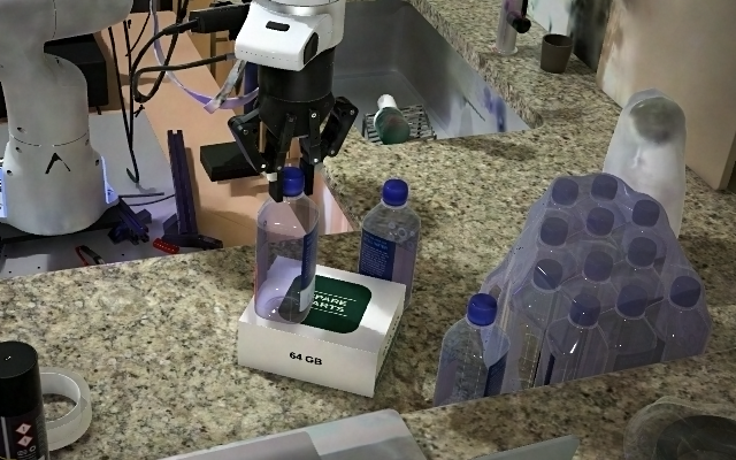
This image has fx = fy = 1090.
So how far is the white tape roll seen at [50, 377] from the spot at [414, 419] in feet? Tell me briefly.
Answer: That's roughly 1.4 feet.
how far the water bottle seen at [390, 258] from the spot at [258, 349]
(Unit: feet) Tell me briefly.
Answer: My estimate is 0.6 feet.
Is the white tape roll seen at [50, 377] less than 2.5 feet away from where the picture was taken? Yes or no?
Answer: No.
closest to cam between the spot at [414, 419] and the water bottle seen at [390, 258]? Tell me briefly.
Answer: Pretty sure it's the spot at [414, 419].
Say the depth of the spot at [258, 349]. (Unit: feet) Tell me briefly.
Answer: Around 4.1 feet.
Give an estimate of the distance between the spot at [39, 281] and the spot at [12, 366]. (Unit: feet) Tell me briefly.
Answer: I get 1.3 feet.
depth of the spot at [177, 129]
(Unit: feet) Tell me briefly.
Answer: Approximately 6.3 feet.
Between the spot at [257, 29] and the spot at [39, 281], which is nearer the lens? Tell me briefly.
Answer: The spot at [257, 29] is nearer the lens.
